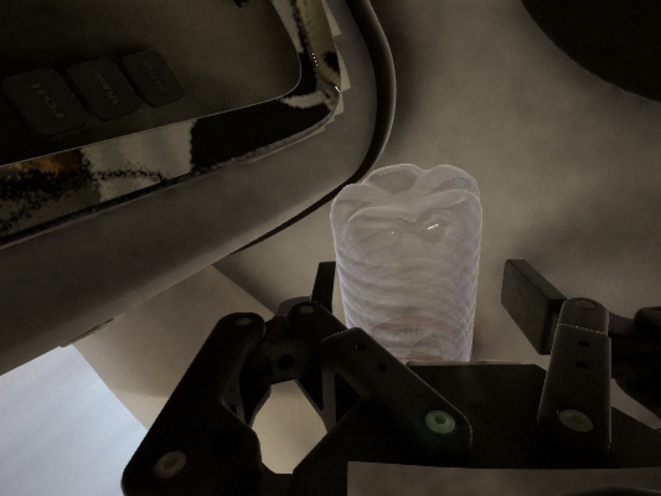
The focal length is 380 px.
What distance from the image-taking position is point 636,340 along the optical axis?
0.108 m

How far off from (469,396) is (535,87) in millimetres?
108

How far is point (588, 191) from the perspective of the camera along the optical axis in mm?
138

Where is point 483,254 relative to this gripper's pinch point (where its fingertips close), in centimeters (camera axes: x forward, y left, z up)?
(0.7, -3.4, 0.9)

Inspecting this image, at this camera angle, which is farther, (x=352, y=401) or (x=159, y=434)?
(x=352, y=401)

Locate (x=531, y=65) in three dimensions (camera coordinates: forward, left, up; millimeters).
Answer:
(128, -69, 62)

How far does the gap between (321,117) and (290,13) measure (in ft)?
0.113

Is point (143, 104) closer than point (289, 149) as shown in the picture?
Yes

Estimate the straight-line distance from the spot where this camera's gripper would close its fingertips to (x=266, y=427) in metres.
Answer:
0.167

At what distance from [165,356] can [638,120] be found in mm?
295

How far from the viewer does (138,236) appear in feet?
0.293

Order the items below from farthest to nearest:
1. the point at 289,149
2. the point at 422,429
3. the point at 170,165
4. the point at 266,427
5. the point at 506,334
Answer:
the point at 266,427 > the point at 506,334 > the point at 289,149 > the point at 170,165 > the point at 422,429

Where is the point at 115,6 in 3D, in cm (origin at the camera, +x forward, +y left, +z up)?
(8.9, 4.9, 5.5)

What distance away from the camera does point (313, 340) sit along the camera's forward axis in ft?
0.344

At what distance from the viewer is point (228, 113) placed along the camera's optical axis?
0.102 m

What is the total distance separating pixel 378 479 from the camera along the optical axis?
0.212ft

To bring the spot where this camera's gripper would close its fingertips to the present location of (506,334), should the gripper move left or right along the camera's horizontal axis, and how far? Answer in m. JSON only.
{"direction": "right", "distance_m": 0.053}

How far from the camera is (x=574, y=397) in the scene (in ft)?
0.246

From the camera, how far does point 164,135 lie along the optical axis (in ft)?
0.299

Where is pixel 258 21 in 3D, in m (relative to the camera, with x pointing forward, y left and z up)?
(0.113, 0.021, 0.066)

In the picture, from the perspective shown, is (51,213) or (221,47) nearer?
(51,213)

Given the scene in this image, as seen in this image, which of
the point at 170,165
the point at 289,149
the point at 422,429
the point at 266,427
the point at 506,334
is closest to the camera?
the point at 422,429

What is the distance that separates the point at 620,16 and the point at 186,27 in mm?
111

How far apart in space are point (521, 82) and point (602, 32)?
3.4 centimetres

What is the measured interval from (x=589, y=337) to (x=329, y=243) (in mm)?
162

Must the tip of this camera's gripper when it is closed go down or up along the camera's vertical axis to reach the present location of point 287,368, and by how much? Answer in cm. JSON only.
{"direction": "down", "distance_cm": 2.5}

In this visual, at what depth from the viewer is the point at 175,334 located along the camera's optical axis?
0.283 meters
